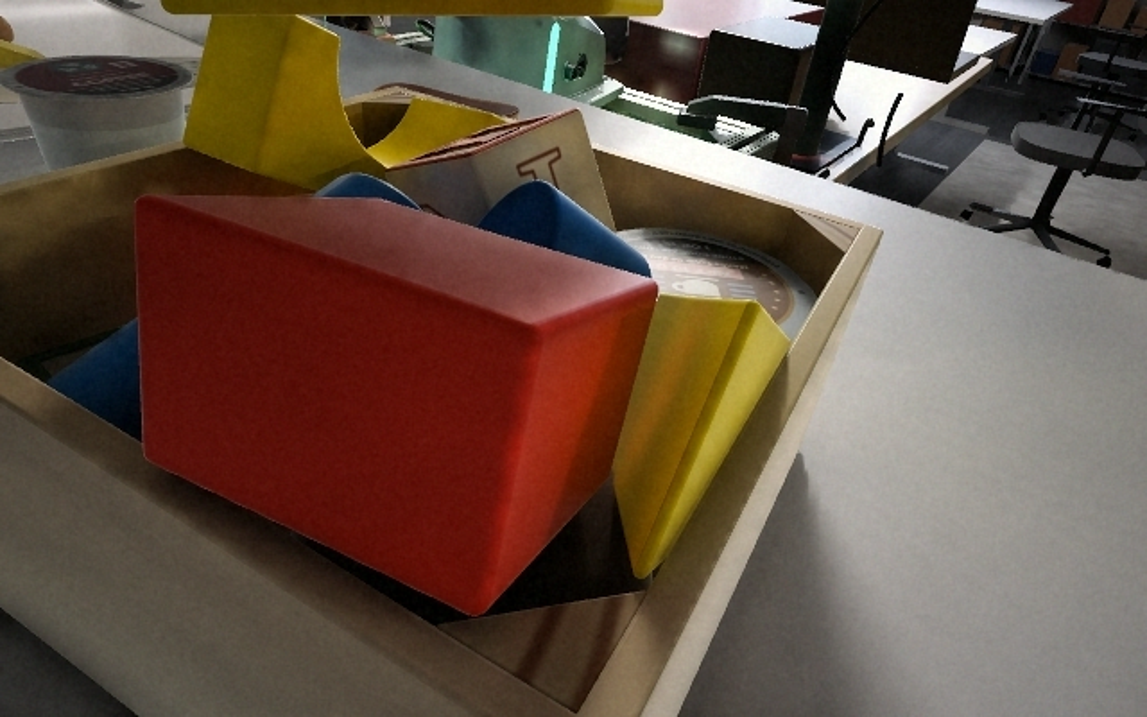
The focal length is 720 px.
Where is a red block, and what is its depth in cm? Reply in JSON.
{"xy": [393, 393], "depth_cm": 5.7}
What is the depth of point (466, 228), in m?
0.085
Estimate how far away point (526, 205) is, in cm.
11.4
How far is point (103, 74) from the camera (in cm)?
22.1
